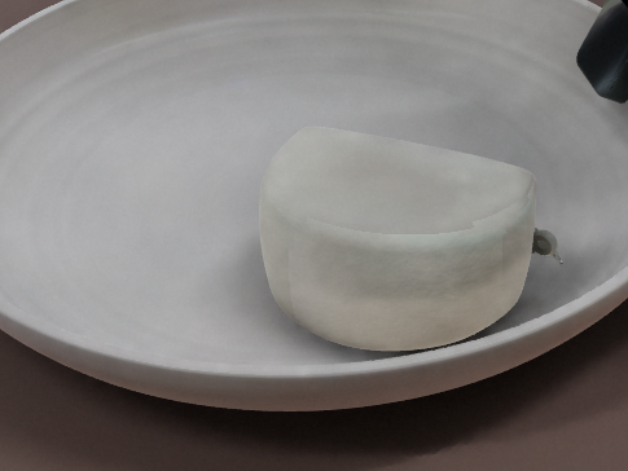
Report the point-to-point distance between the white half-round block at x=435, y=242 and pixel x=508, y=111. Estimated: 11.3 cm.
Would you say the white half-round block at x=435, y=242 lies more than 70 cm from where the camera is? No.
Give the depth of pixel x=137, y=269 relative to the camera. Maybe 34.5 cm.
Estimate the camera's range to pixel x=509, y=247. Around 30.4 cm.
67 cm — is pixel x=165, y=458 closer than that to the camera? Yes.
